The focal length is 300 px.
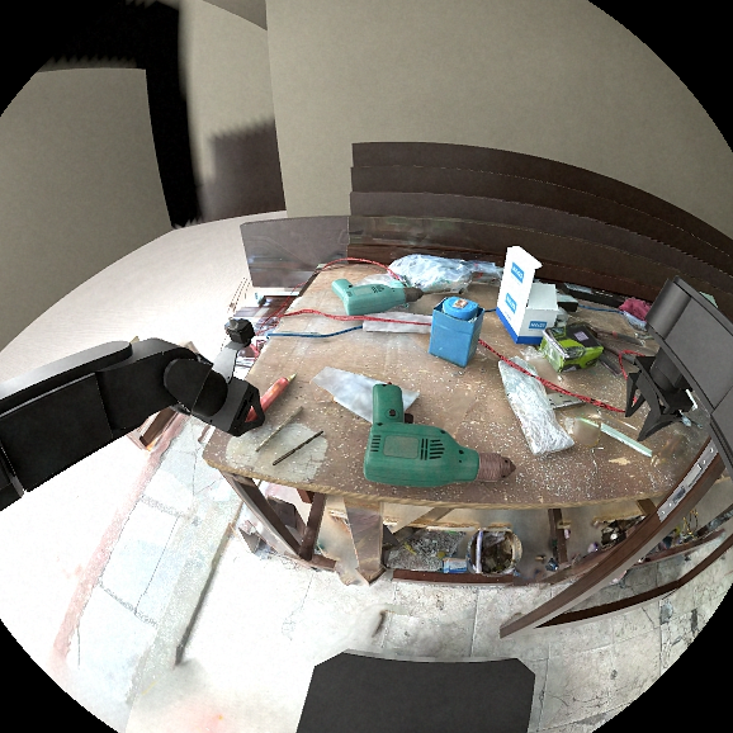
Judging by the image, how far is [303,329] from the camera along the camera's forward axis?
62.1 centimetres

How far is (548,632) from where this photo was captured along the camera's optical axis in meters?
0.629

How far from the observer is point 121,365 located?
19.2cm

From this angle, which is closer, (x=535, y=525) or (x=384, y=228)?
(x=384, y=228)

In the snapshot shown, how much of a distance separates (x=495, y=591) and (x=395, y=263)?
1168mm

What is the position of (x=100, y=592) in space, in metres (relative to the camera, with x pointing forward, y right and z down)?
(0.832, -1.459, 1.266)

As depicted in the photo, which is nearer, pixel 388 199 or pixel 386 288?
pixel 386 288

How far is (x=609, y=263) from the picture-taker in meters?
0.739

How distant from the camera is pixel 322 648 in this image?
679mm

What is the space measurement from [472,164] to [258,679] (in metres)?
1.857

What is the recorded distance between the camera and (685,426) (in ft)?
1.120

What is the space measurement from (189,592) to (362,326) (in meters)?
1.188

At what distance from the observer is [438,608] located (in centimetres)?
78.6

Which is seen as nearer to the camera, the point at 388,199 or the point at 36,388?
the point at 36,388

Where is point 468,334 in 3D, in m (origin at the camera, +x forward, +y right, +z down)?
(0.459, 0.163, -0.052)

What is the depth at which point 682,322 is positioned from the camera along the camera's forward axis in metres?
0.178

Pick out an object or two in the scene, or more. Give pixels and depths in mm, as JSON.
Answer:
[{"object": "white cardboard screw box", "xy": [521, 329], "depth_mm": 531}, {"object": "blue box", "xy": [449, 343], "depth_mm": 495}, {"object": "plastic sleeve", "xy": [542, 431], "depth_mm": 366}, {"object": "green drill", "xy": [401, 447], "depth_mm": 319}]

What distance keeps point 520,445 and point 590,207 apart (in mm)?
923
